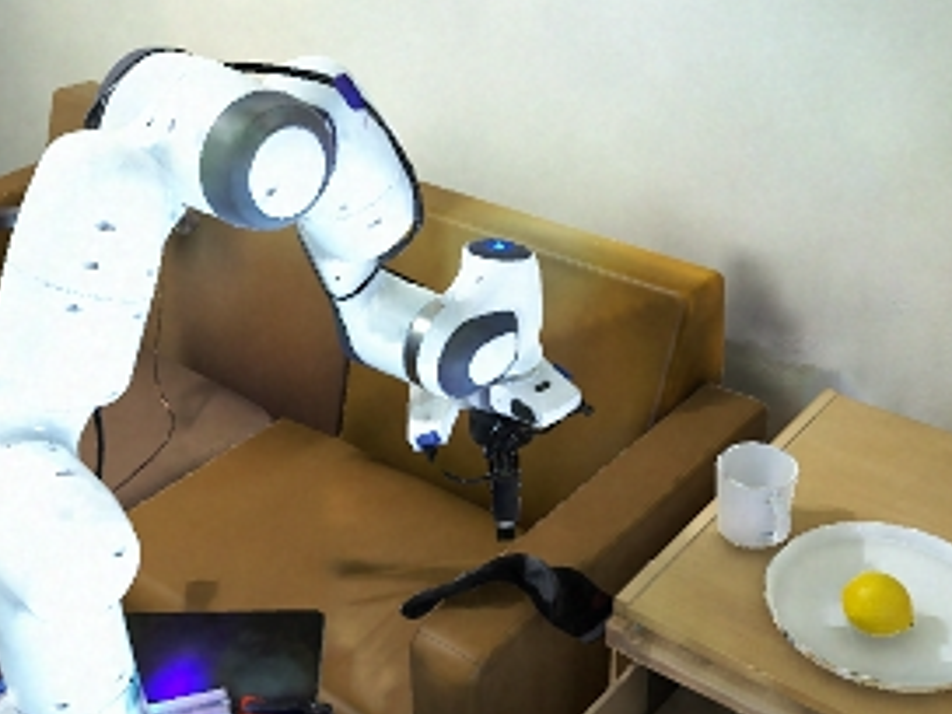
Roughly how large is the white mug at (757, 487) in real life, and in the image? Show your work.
Physical size ≈ 12.4 cm
Edge pixels: (757, 444), (757, 546)
Size in the image = 546 - 444 = 102 px
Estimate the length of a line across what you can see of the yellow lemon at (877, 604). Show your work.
Physical size ≈ 7.0 cm
Edge pixels: (854, 581), (902, 629)
Size in the image = √((902 - 854)² + (629 - 581)²) = 68 px
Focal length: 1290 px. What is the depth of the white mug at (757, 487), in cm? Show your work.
Depth = focal length × physical size / size in the image = 1290 × 12.4 / 102 = 156.8 cm
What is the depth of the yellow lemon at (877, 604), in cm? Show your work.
Depth = focal length × physical size / size in the image = 1290 × 7.0 / 68 = 132.8 cm
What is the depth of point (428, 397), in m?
1.406
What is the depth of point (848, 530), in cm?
153.9
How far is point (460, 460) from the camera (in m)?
2.098
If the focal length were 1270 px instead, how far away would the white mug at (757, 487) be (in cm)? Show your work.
Depth = focal length × physical size / size in the image = 1270 × 12.4 / 102 = 154.4 cm
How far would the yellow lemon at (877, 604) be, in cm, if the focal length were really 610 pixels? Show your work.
Depth = focal length × physical size / size in the image = 610 × 7.0 / 68 = 62.8 cm
